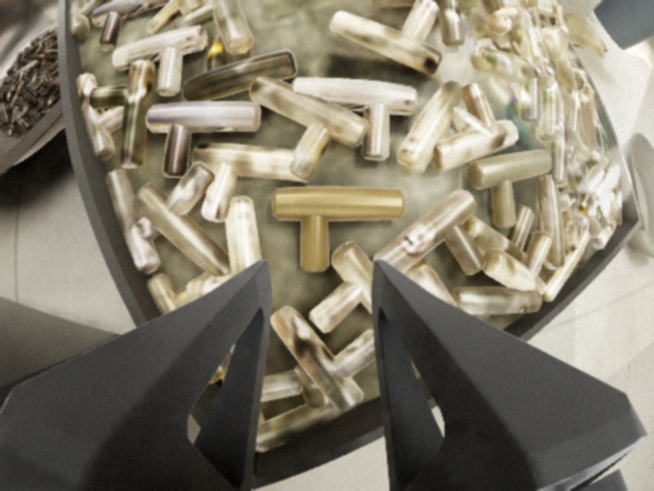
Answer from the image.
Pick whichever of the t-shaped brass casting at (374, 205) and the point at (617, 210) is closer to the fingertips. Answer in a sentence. Of the t-shaped brass casting at (374, 205) and the point at (617, 210), the fingers are closer to the t-shaped brass casting at (374, 205).
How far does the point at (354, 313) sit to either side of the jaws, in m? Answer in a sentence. To be in line with the point at (354, 313), the fingertips should slide 0.013 meters to the right.
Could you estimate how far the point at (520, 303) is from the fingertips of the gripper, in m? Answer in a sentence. Distance from the claw tips to the point at (520, 303) is estimated at 0.094 meters.
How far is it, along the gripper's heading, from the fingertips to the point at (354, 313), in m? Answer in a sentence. The point at (354, 313) lies ahead of the gripper tips, along the gripper axis, by 0.016 meters.
